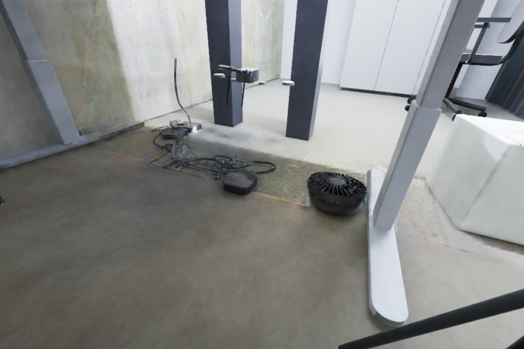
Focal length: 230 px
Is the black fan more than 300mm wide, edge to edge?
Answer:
No
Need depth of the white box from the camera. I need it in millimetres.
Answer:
658
